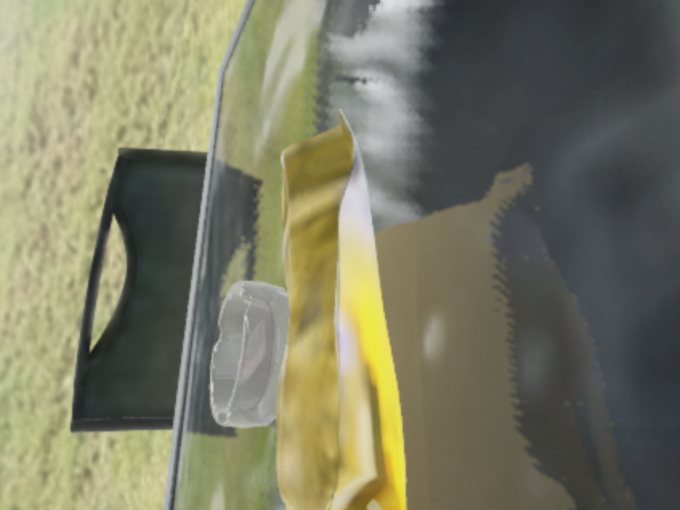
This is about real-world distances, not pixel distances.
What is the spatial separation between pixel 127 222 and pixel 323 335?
2.903 feet

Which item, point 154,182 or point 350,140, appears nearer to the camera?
point 350,140

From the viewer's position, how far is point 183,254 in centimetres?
101.2

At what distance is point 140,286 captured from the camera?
1.00 m

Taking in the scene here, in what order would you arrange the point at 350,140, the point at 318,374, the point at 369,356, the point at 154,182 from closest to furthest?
the point at 369,356
the point at 318,374
the point at 350,140
the point at 154,182

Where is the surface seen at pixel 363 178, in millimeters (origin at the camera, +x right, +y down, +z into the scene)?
(10, -31, 237)

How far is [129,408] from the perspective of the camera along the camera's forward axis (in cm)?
91.1

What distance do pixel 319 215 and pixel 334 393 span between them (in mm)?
81

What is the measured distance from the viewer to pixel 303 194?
0.27 metres

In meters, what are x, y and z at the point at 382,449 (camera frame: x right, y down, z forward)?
(0.013, 0.060, 0.178)

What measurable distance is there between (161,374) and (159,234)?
24.4 centimetres

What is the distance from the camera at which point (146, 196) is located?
3.370 feet

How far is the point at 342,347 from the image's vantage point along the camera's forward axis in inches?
7.32

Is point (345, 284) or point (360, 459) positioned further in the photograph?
point (345, 284)

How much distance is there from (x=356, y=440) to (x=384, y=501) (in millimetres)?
19

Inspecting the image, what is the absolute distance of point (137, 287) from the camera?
100.4 centimetres

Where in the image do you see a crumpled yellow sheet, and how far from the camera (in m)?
(323,368), 0.218 m

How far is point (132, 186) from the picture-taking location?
1033mm
